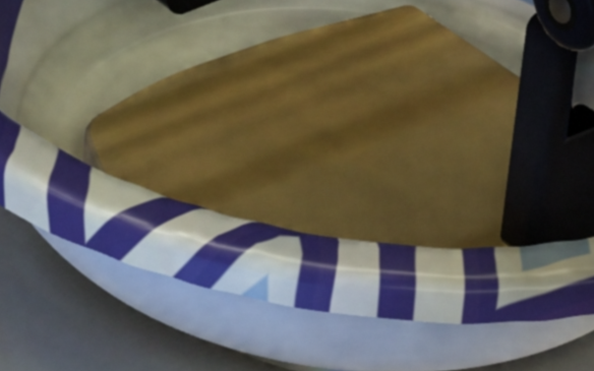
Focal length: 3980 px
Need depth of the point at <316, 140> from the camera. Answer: around 57.6 cm
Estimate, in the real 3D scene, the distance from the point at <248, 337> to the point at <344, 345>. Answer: around 1.3 cm
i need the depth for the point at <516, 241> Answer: around 53.6 cm
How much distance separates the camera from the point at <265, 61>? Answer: around 59.1 cm
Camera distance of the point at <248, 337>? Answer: around 53.5 cm
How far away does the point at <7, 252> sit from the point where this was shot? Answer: around 56.4 cm
